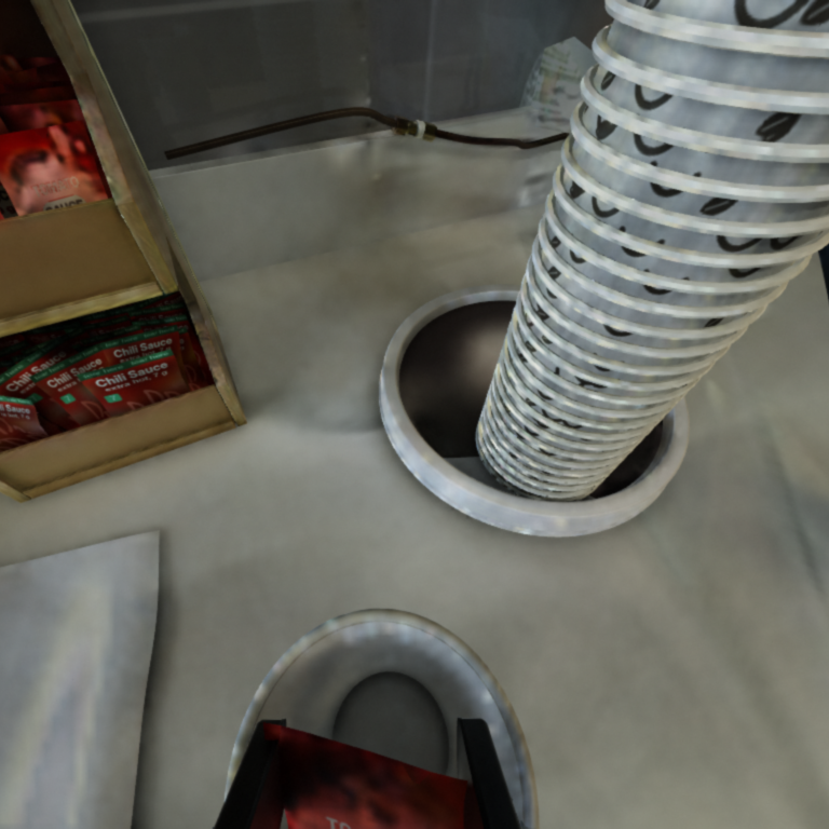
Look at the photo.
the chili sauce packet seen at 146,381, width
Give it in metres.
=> 0.033m
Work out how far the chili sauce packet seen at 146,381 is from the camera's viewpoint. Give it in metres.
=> 0.274m
